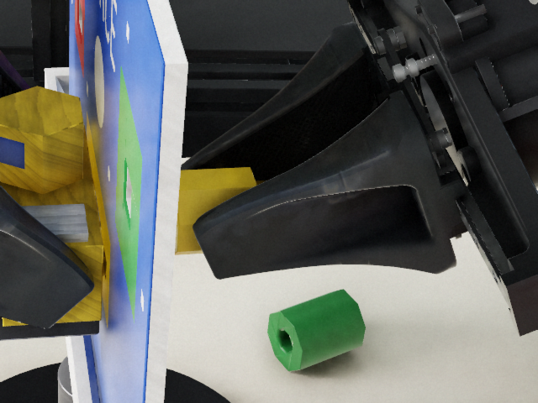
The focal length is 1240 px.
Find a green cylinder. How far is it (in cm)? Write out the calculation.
Pixel: (297, 349)
Edges: (271, 346), (361, 314)
Span in pixels = sqrt((361 - 271)^2 + (346 - 314)^2) = 96 px
Actual span: about 4.1 cm
Depth = focal length * actual span / span in pixels = 1240 * 4.1 / 96 = 53.0 cm
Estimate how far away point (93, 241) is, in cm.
34.4
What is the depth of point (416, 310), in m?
0.572
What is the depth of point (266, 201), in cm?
36.0
